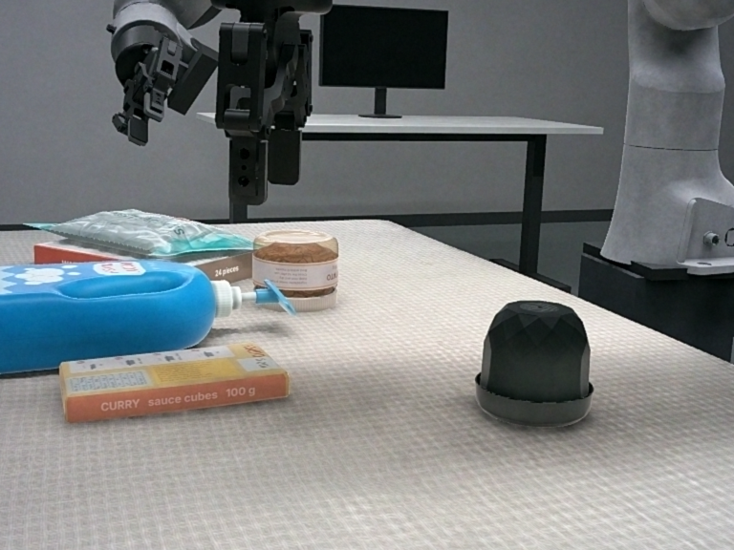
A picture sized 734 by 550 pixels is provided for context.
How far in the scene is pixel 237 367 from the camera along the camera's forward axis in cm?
68.7

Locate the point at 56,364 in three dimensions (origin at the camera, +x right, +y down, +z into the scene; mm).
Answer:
(-230, 66, 720)

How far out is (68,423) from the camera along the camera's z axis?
2.046 feet

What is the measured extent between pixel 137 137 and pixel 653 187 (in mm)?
603

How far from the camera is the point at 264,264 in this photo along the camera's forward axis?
3.004ft

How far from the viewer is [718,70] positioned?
1156 mm

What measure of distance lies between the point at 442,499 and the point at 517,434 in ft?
0.377

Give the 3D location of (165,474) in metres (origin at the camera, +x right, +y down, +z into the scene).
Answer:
(-0.114, 0.113, 0.553)

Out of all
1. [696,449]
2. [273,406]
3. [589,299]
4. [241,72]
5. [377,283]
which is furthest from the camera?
[589,299]

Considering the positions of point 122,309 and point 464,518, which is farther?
point 122,309

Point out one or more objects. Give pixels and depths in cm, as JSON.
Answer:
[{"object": "clear glass jar", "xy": [299, 258], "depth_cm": 90.4}, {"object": "black dish", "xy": [512, 412], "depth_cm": 64.0}, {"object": "black faceted container", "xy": [552, 339], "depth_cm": 63.3}]

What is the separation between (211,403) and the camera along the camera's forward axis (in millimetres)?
657

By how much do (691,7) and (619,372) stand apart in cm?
48.4

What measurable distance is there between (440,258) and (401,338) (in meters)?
0.372

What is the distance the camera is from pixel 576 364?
640 mm

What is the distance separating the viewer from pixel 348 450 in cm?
59.6

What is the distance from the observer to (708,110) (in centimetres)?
113.0

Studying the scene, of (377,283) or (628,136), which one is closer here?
(377,283)
